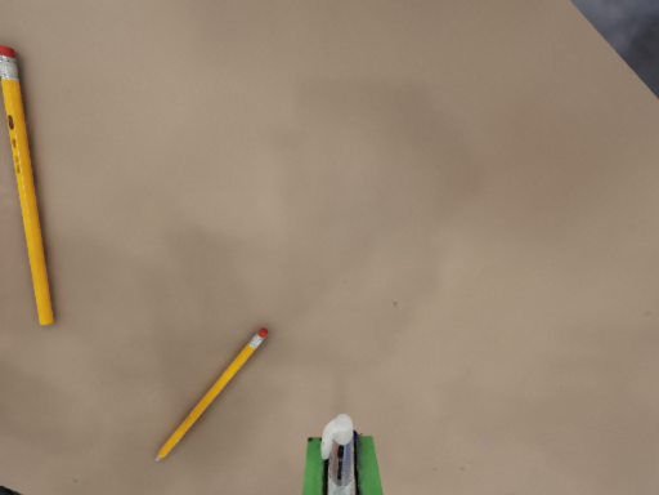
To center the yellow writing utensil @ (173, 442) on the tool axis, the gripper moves 146 mm left and 94 mm down.
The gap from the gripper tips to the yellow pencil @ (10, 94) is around 273 mm.
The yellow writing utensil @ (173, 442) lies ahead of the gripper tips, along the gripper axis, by 120 mm.
